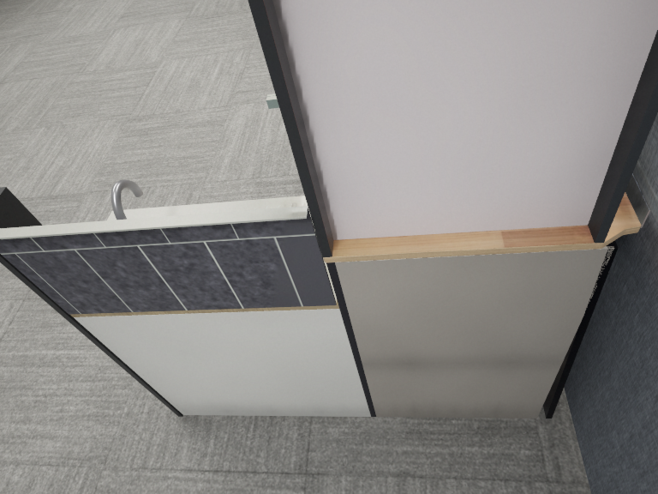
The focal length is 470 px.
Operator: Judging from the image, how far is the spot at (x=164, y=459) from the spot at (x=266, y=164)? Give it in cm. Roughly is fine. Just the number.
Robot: 105
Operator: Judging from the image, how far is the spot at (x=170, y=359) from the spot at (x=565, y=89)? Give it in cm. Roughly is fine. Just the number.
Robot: 81
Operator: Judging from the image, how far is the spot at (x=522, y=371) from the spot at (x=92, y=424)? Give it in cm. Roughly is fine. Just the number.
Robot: 104
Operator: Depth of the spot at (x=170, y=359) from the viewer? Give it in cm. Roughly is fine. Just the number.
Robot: 92
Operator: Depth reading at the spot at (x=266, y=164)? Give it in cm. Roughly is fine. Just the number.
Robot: 175
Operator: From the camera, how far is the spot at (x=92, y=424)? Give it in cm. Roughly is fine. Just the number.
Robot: 119
